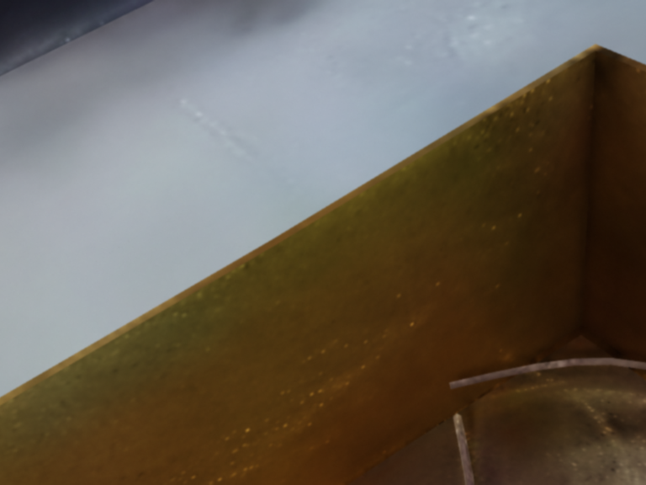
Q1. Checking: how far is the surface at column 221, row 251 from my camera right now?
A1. It's roughly 26.3 inches from the lens.

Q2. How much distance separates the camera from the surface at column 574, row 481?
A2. Estimated at 16.9 inches.

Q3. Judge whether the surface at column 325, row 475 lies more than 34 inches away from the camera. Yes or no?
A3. No

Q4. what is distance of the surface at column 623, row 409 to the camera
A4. I'd estimate 18.4 inches.

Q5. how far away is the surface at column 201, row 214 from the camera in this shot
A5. It's about 27.7 inches away.

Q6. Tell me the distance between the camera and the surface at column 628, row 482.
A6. It's about 16.8 inches away.

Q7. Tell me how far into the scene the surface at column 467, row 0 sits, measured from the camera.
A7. Its depth is about 33.2 inches.

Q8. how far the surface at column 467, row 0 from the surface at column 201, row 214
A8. It's about 13.7 inches.

